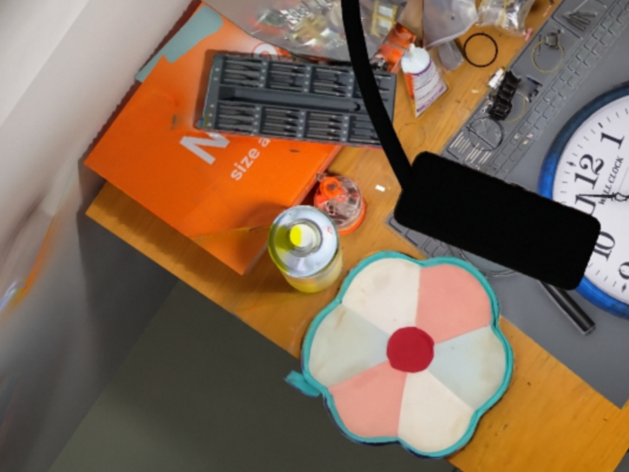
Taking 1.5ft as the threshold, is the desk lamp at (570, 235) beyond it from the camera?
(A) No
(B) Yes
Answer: (B) Yes
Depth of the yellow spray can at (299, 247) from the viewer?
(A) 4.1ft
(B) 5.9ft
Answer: (A) 4.1ft
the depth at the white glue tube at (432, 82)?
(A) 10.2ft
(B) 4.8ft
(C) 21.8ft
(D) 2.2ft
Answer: (B) 4.8ft
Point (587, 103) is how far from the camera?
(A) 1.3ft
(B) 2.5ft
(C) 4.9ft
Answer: (C) 4.9ft
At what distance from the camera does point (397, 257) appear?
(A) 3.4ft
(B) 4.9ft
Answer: (B) 4.9ft
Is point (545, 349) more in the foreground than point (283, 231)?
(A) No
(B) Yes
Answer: (A) No
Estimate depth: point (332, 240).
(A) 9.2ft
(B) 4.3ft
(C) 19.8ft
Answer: (B) 4.3ft
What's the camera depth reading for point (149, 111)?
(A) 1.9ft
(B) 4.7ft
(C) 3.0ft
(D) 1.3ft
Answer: (B) 4.7ft
